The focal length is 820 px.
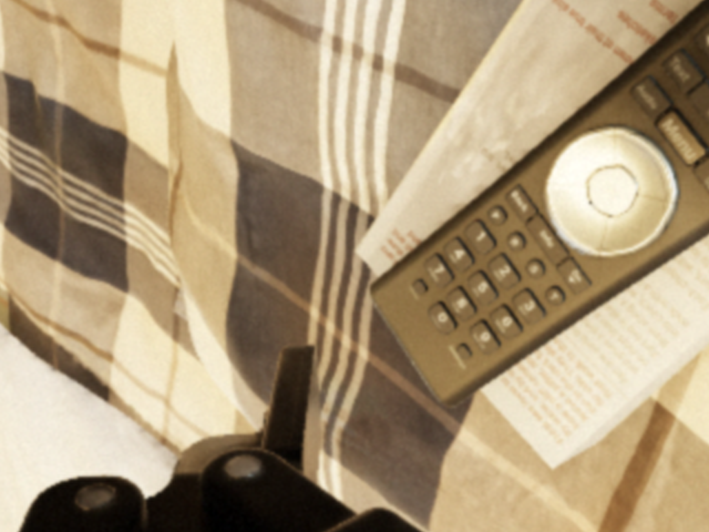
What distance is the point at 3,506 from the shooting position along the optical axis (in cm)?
85.3

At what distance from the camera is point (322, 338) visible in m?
0.422

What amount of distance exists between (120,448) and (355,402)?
1.361ft

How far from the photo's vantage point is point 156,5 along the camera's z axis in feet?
1.884

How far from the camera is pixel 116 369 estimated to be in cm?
77.8

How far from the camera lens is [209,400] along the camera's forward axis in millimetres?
712

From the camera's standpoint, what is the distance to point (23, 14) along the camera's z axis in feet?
2.160

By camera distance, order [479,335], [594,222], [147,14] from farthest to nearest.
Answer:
1. [147,14]
2. [479,335]
3. [594,222]

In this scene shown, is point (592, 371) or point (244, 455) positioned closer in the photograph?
point (244, 455)

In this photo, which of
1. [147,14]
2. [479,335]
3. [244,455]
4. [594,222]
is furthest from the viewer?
[147,14]

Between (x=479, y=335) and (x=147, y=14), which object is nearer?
(x=479, y=335)

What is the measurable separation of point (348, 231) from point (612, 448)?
146mm

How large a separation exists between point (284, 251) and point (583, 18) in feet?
0.723

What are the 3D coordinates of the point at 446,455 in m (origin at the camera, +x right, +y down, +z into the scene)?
(0.042, 0.086, 0.372)

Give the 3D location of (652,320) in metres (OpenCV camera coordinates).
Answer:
(0.088, 0.016, 0.241)

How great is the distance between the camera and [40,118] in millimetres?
700

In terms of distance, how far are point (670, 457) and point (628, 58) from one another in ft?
0.476

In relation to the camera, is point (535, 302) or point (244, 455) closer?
point (244, 455)

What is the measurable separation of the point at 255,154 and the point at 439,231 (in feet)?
0.524

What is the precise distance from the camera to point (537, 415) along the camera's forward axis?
0.895ft

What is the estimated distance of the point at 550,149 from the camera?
0.227m

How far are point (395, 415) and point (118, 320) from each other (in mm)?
440

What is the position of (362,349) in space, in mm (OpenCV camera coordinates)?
(4, 41, 400)
